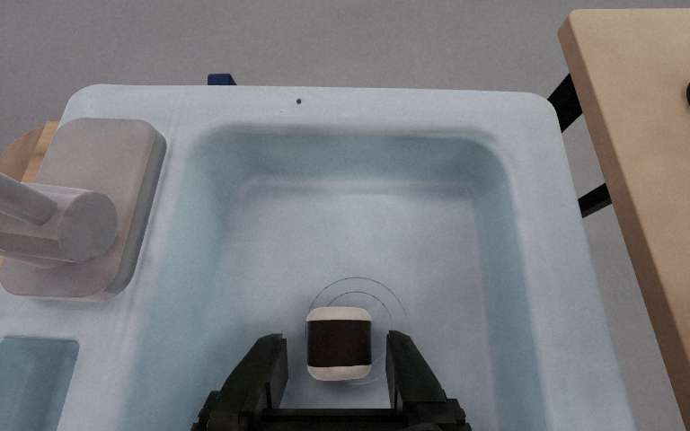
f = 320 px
Aligning the TCP with point (127, 96) requires a shift to the left.
The approach-axis offset between the TCP and point (342, 184) is 79 mm.
Moving straight along its axis, the tool tip reaches the level of point (342, 253) after 51 mm.
